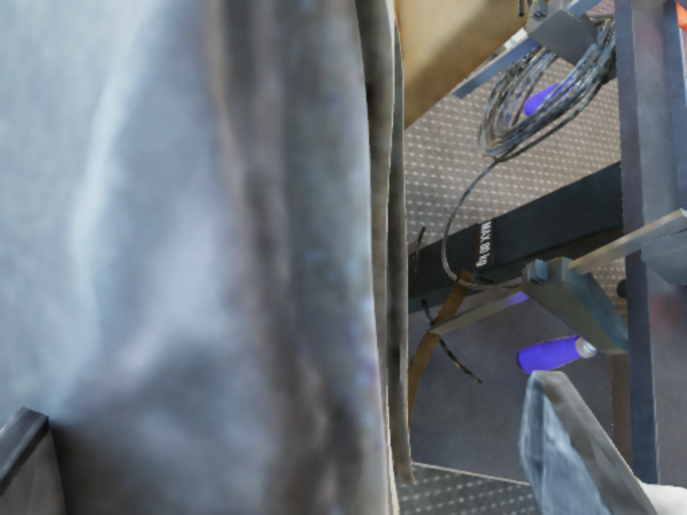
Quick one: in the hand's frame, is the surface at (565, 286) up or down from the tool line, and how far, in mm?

The up/down offset of the surface at (565, 286) from the tool axis, in the gripper frame, is 100 millimeters down.

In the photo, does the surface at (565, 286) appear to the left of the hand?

no

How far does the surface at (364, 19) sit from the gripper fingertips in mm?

The fingertips are 100 millimeters from the surface at (364, 19).

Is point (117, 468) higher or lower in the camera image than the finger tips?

In the camera image, point (117, 468) appears lower than the finger tips.

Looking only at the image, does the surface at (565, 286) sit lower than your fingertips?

No.

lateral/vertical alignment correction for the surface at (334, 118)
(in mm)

The offset is 5 millimeters right and 51 millimeters up.

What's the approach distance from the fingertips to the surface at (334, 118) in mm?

About 22 millimeters along the axis.

